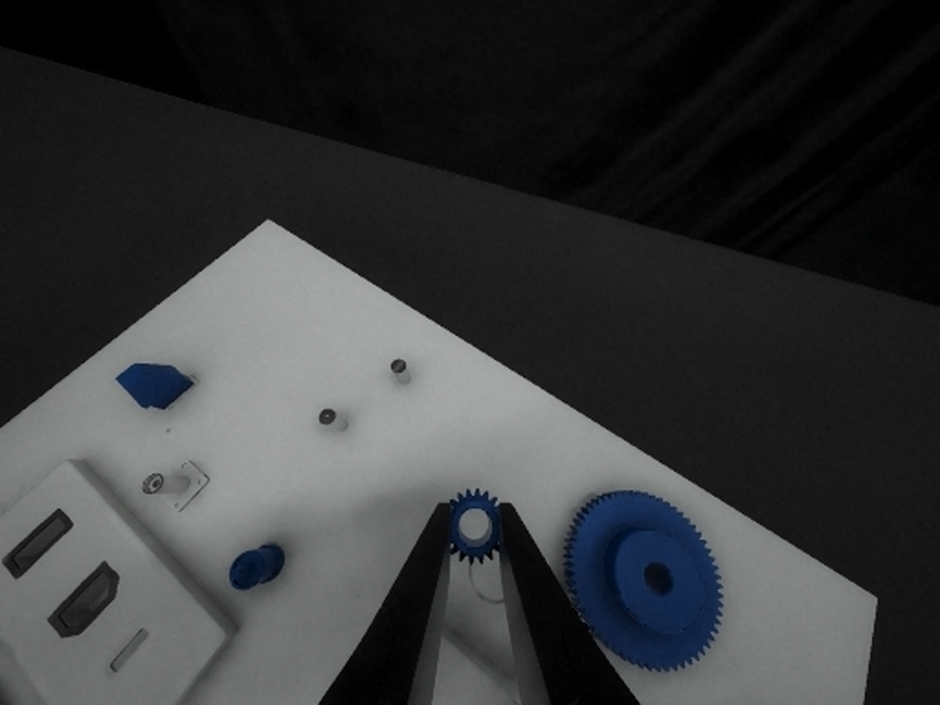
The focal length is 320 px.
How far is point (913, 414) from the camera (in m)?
0.181
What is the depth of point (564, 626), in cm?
6.6
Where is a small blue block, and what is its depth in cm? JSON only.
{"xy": [171, 382], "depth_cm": 16.4}
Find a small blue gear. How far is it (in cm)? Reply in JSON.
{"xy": [476, 548], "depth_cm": 9.6}
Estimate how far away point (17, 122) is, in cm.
28.4
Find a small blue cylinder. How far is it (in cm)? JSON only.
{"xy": [270, 566], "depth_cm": 13.4}
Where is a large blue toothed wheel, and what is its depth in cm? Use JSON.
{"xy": [628, 597], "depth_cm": 12.2}
